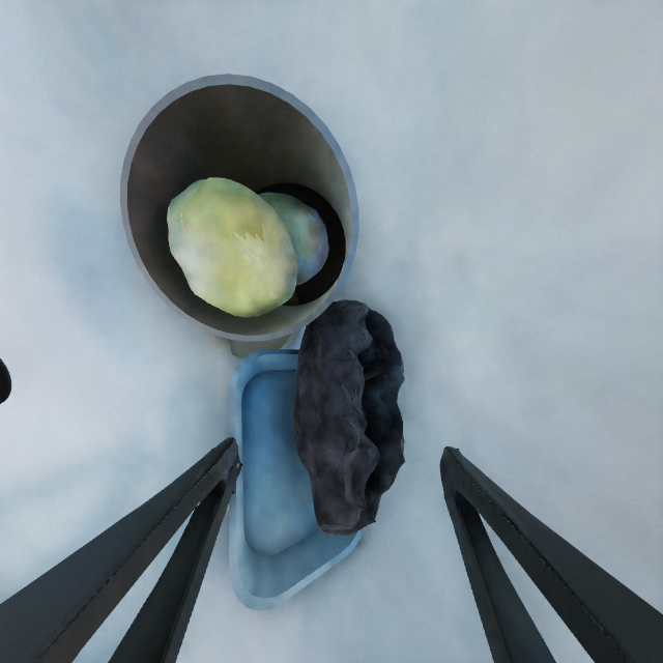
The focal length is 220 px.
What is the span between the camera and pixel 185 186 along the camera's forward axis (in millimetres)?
98

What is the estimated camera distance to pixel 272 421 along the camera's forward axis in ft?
0.432

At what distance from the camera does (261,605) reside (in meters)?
0.091

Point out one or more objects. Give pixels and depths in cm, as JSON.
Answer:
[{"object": "yellow green sponge", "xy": [261, 253], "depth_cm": 8.1}, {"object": "black cloth", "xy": [359, 383], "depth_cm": 10.0}]

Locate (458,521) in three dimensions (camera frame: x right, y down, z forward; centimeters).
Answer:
(4.5, 6.7, 7.7)

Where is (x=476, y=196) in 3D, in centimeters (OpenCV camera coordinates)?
(7.4, -6.9, 11.2)

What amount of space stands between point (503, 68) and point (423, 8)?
46 millimetres

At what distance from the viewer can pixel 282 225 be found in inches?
3.62

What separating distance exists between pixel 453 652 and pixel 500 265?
0.188 meters

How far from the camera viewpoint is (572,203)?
0.088m

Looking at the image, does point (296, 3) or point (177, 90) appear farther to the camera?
point (296, 3)

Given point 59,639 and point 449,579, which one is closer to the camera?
point 59,639

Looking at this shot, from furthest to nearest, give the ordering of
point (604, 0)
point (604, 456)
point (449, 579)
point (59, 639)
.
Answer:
point (449, 579) → point (604, 456) → point (604, 0) → point (59, 639)

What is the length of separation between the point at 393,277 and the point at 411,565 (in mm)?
171

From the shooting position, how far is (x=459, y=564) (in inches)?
4.66

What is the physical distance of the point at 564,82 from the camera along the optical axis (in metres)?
0.079

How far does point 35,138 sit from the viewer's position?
0.100 metres

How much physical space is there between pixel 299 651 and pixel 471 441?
139 millimetres
